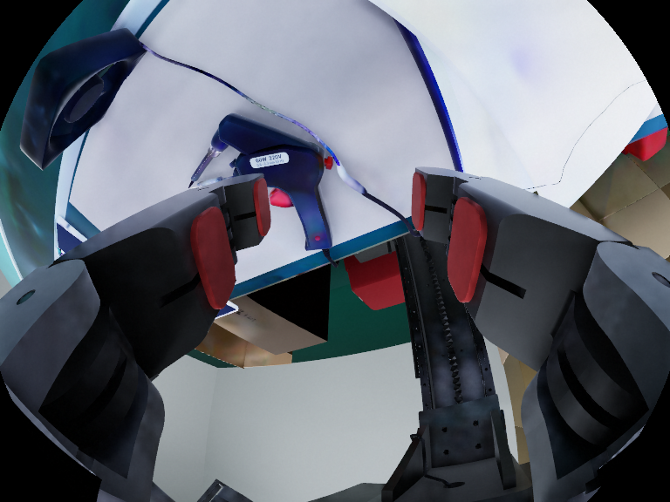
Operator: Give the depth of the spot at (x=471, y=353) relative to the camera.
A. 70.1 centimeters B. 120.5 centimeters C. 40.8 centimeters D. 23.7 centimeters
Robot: C.
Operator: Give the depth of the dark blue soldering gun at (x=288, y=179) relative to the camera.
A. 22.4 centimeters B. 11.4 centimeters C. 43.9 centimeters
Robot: A.
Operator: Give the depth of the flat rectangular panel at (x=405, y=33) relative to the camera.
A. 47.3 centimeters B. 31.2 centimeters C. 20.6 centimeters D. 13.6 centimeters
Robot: D.
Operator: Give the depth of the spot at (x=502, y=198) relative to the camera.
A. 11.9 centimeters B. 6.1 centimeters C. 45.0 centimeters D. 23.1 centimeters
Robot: B.
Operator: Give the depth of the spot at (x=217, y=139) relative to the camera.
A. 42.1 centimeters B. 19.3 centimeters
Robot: B.
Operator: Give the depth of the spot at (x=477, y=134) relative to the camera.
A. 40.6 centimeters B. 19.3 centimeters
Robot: B.
